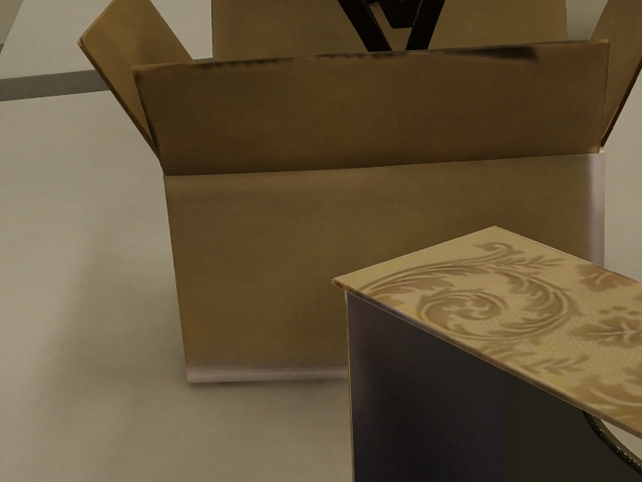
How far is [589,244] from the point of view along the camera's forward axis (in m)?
0.647

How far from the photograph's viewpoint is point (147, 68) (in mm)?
588

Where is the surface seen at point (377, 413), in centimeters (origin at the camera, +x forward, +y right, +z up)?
(53.1, 2.2, -6.7)

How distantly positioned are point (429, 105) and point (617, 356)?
19.6 centimetres

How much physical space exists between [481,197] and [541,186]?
0.092 ft

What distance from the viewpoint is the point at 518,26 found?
777mm

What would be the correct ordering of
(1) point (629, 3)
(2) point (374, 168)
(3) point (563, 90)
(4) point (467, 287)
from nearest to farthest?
1. (4) point (467, 287)
2. (3) point (563, 90)
3. (2) point (374, 168)
4. (1) point (629, 3)

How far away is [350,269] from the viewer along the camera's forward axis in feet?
2.168

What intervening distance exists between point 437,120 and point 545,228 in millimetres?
80

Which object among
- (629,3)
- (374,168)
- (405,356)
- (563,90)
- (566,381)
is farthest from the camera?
(629,3)

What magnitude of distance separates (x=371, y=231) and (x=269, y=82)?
0.099 m

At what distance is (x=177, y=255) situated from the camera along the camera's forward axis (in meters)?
0.665

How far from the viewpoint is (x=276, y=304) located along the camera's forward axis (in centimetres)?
67.1

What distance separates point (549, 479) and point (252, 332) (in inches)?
7.13

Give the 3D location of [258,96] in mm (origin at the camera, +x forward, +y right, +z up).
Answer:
(601, -28, 64)

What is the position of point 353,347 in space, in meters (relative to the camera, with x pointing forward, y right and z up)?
(0.514, 0.012, -0.040)

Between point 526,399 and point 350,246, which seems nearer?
point 526,399

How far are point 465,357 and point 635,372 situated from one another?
5.11 inches

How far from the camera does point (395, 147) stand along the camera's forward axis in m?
0.627

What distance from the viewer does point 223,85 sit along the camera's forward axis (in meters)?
0.595

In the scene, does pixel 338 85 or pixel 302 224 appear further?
pixel 302 224

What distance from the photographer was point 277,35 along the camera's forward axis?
789 mm

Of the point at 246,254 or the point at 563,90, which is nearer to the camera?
the point at 563,90
